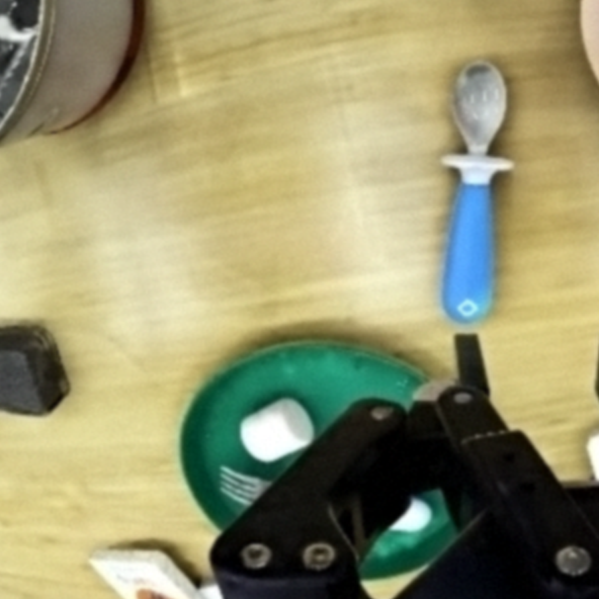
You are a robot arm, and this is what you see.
**Question:** What's the camera depth reading for the surface at [587, 235]?
(A) 47.0 cm (B) 24.9 cm
**Answer:** B

**Question:** What's the camera depth reading for the small white board book at pixel [146, 577]?
(A) 20.3 cm (B) 74.7 cm (C) 10.6 cm (D) 39.0 cm
**Answer:** D

**Question:** What's the camera depth reading for the surface at [17, 59]?
(A) 8.6 cm (B) 20.8 cm (C) 32.3 cm (D) 13.4 cm
**Answer:** B

**Question:** What's the camera depth reading for the surface at [136, 569]?
(A) 19.2 cm (B) 38.9 cm
**Answer:** B

**Question:** What's the camera depth reading for the surface at [367, 535]?
(A) 5.2 cm (B) 24.1 cm (C) 11.2 cm (D) 2.4 cm
**Answer:** C

**Question:** What's the camera depth reading for the surface at [430, 543]?
(A) 17.1 cm (B) 33.5 cm
**Answer:** B

**Question:** Distance from the surface at [191, 146] to the small white board book at pixel [146, 577]?
(A) 142.8 cm (B) 67.4 cm (C) 31.8 cm
**Answer:** C

